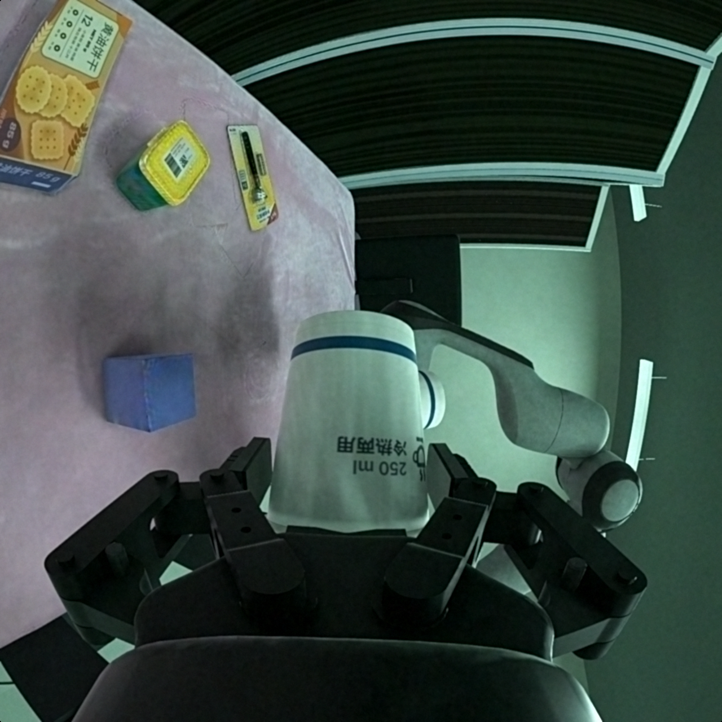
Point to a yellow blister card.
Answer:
(256, 205)

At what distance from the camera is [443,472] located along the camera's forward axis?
123 mm

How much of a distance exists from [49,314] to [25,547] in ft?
0.72

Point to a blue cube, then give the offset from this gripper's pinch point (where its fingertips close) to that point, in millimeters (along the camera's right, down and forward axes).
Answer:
(150, 383), offset (-185, -23, 129)

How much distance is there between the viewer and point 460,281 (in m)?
1.33

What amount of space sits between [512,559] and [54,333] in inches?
14.74

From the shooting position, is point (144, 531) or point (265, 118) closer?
point (144, 531)

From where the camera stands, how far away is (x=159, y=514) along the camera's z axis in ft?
0.30

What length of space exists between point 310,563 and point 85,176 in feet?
1.29

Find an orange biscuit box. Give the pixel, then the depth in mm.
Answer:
[51, 133], 160 mm

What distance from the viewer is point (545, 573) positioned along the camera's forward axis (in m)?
0.08

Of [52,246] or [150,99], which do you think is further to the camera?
[150,99]

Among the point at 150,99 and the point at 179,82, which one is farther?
the point at 179,82

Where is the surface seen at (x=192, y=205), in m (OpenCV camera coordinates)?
(-0.226, -0.209, 0.401)

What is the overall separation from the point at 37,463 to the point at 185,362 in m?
0.18

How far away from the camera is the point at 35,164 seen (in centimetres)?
15.7

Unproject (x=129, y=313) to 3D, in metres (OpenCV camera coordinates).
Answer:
(-0.255, -0.052, 0.326)

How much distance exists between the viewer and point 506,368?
0.49 m

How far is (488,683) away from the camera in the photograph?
0.065ft

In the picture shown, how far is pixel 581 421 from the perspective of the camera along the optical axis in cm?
44.8
